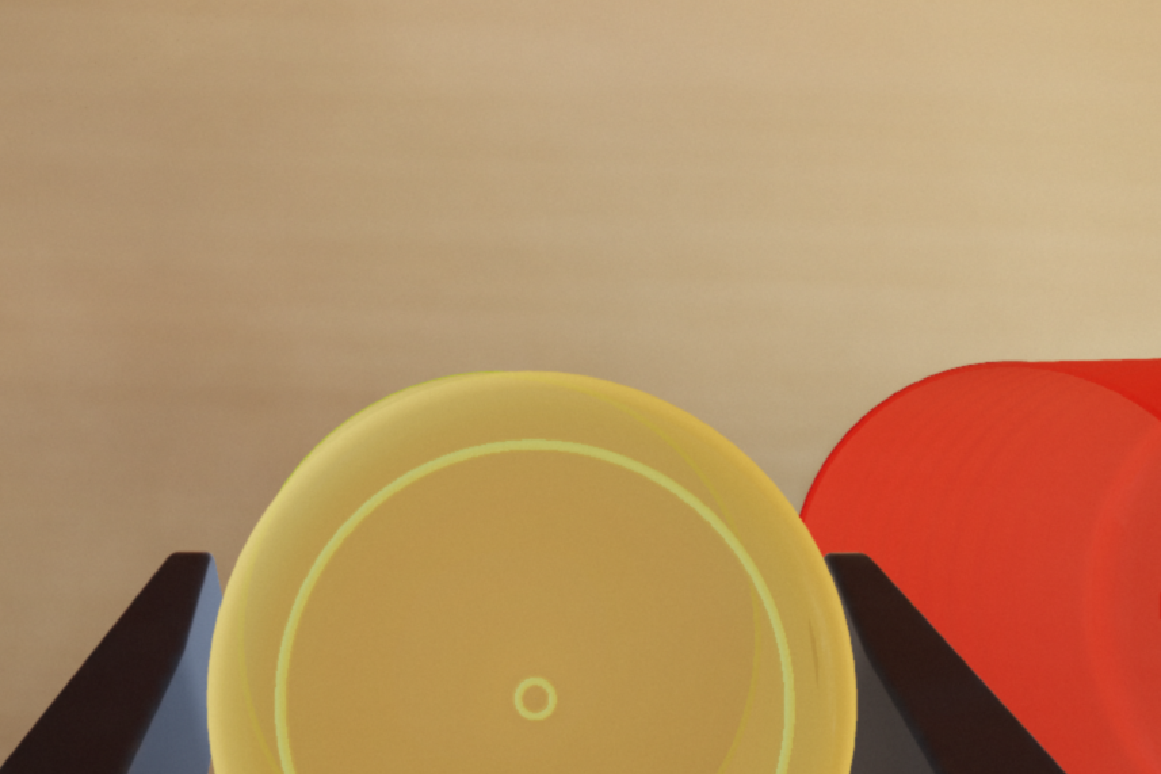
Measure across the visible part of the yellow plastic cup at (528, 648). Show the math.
Physical size ≈ 5.2 cm
Opposite edges: (211, 648), (851, 648)
Size in the image = 851 - 211 = 640 px
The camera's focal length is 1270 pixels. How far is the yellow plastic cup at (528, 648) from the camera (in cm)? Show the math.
Depth = focal length * physical size / size in the image = 1270 * 5.2 / 640 = 10.3 cm
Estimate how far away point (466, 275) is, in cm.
21.5
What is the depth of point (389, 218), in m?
0.217
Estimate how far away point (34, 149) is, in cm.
21.8
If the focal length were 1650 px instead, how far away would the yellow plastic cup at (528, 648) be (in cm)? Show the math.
Depth = focal length * physical size / size in the image = 1650 * 5.2 / 640 = 13.4 cm
